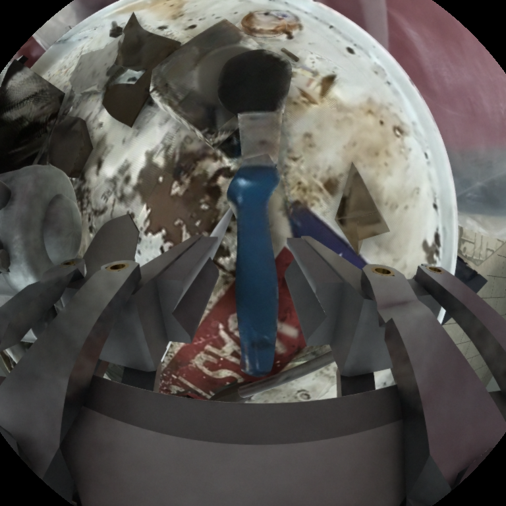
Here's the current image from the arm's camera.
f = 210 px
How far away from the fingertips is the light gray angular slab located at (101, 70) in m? The gap from the gripper tips to the light gray angular slab located at (101, 70) is around 0.217 metres.
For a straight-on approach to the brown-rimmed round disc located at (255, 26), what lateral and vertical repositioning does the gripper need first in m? Before approaching the brown-rimmed round disc located at (255, 26), the arm must first move 0.002 metres right and 0.180 metres up.
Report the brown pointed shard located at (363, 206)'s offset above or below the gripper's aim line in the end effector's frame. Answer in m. In the tool frame, the vertical correction needed to align with the brown pointed shard located at (363, 206) is 0.027 metres up.
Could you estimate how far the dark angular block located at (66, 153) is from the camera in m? Relative to the camera, the dark angular block located at (66, 153) sits at a depth of 0.110 metres.
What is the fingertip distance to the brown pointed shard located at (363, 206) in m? The Euclidean distance from the gripper fingertips to the brown pointed shard located at (363, 206) is 0.070 metres.
